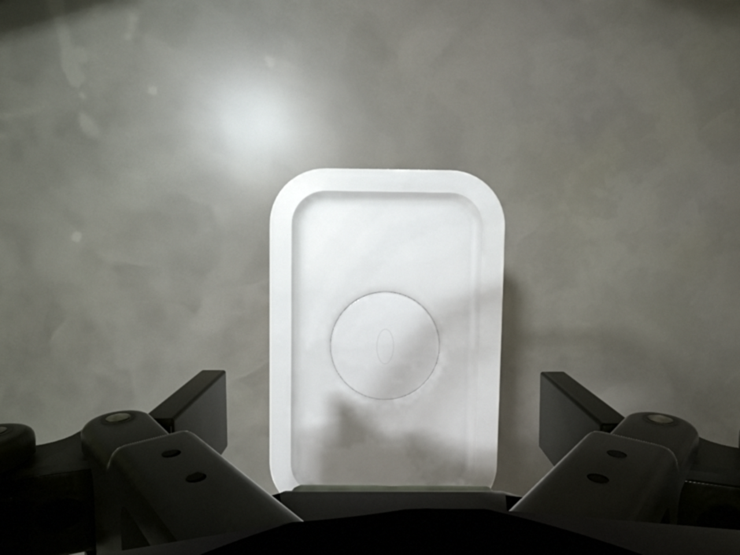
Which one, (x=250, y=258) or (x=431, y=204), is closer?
(x=431, y=204)

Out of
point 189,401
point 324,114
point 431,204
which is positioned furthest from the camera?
point 324,114

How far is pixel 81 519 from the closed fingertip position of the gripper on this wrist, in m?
0.08

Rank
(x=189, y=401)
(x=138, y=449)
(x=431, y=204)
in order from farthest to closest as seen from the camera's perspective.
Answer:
(x=431, y=204) > (x=189, y=401) > (x=138, y=449)

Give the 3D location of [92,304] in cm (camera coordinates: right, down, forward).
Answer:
(-21.8, 2.2, 38.2)

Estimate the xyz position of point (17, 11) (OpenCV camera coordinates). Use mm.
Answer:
(-266, -200, 367)

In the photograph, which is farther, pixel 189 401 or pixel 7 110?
pixel 7 110

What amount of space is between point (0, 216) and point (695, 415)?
22.39 inches

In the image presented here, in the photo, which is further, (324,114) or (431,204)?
(324,114)

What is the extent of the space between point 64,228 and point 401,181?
0.983 feet

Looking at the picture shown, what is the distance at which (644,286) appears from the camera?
0.38m

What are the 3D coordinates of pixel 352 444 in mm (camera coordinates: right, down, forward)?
(-8, 77, 225)

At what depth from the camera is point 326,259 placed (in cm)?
21.9

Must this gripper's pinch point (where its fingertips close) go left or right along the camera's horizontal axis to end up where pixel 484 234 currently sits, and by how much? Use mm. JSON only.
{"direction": "right", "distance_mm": 48}

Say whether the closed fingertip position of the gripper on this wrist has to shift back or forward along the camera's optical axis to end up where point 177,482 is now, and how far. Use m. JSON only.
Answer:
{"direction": "back", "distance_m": 0.089}

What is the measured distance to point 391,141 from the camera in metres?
0.37

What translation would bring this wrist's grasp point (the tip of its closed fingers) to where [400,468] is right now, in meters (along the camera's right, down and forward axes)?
(0.011, 0.053, 0.078)

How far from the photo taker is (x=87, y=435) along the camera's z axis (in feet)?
0.28

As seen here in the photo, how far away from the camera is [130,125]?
372 mm

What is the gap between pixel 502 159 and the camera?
1.227ft

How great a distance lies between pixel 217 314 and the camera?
0.38 metres

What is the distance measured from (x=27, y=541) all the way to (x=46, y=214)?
366mm

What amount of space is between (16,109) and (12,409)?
0.23 metres

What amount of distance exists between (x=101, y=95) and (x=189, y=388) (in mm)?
344

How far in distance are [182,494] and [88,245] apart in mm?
382

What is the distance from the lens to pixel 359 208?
0.22 m

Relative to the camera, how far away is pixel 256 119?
1.221ft
